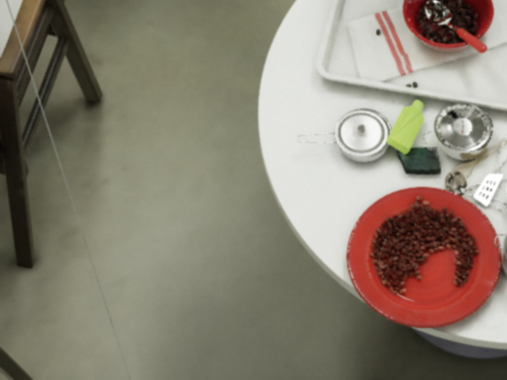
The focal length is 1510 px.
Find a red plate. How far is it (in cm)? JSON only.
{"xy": [445, 299], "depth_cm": 250.7}
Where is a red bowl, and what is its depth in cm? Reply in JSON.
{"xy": [483, 3], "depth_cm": 275.1}
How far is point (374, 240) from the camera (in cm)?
254.9
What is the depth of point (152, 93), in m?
3.566
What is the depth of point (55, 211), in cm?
340.9
